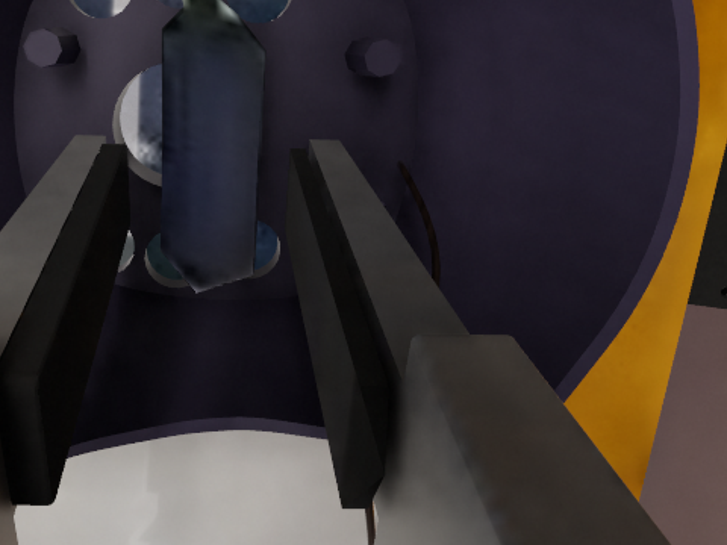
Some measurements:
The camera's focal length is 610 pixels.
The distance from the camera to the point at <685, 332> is one hundred ten centimetres.
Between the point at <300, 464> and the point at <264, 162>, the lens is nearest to the point at <264, 162>.
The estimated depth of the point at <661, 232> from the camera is eight centimetres.
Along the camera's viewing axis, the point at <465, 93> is ten centimetres out.
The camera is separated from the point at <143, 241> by ten centimetres.
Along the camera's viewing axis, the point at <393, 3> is ten centimetres out.
